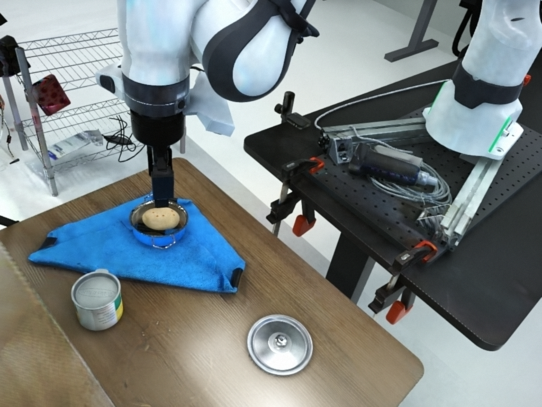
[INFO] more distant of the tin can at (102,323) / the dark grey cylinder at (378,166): The dark grey cylinder
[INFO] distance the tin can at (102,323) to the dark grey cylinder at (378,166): 53.6 cm
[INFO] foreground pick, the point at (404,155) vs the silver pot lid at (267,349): The silver pot lid at (267,349)
